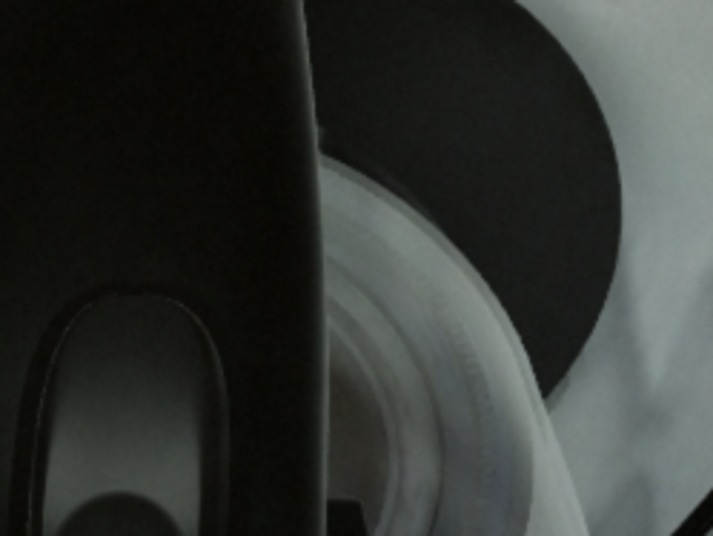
How far does the spot at pixel <322, 411> sit from the spot at pixel <95, 38>, in mm? Answer in a sentence.
The straight-line distance between the spot at pixel <95, 38> and the spot at pixel <322, 411> is 41 mm.

Measure the straight-line distance from the spot at pixel <55, 451> to the spot at pixel <628, 293>. Report lengths in mm. Answer in a sentence.
In the real scene, the spot at pixel <55, 451> and the spot at pixel <628, 293> are separated by 268 mm, point to point.

Looking at this photo, is the spot at pixel <322, 411> farther from the camera than the spot at pixel <628, 293>? Yes or no?
No.

The spot at pixel <95, 38> closer than the spot at pixel <55, 451>? Yes or no?
No.

